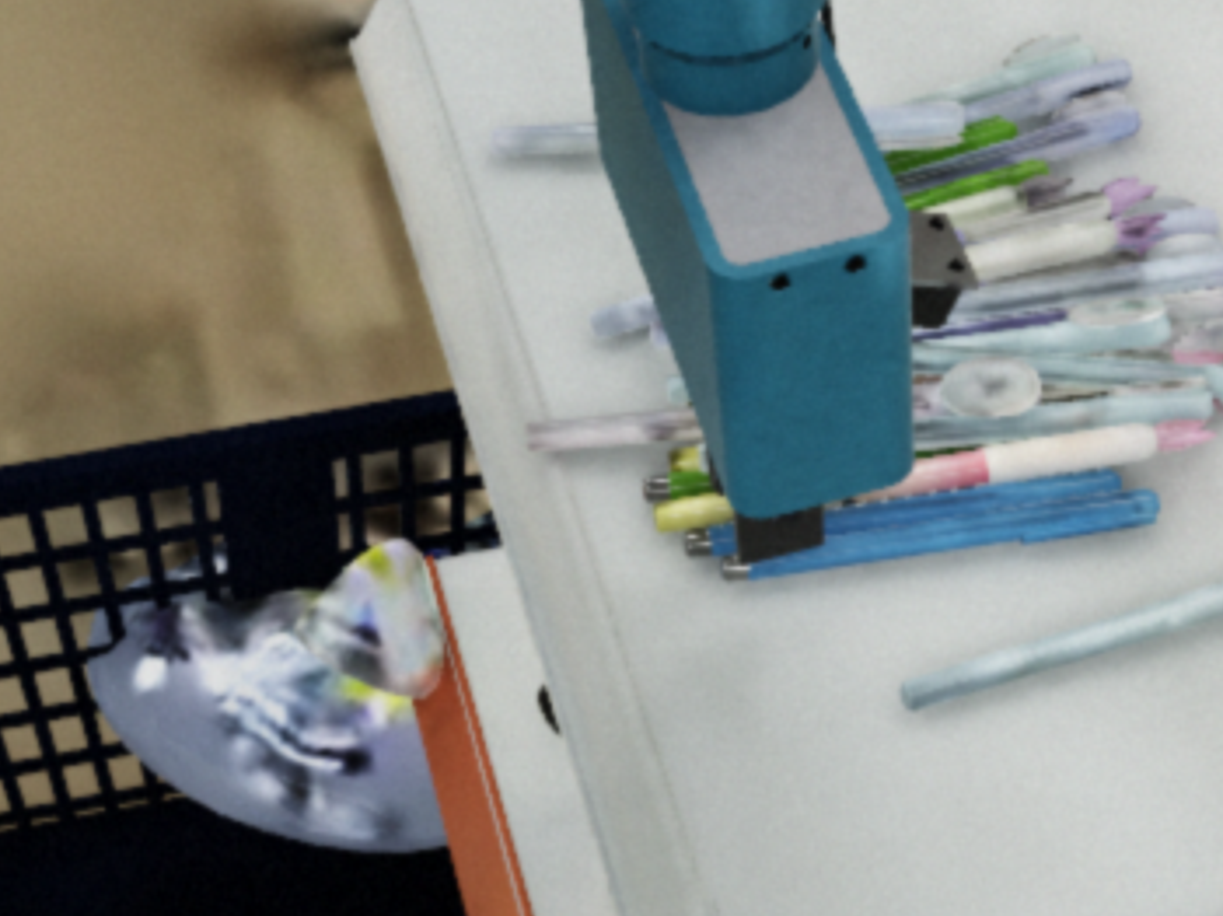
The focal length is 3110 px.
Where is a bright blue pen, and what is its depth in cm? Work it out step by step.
Position in the image: (1008, 529)
Edge pixels: (720, 572), (1159, 504)
Apparent size = sqrt((1159 - 720)**2 + (572 - 504)**2) = 444 px
Physical size ~ 12.8 cm
Depth = focal length * physical size / apparent size = 3110 * 12.8 / 444 = 89.7 cm
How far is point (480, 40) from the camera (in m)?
1.039
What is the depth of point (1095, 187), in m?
0.989
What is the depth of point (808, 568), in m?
0.876
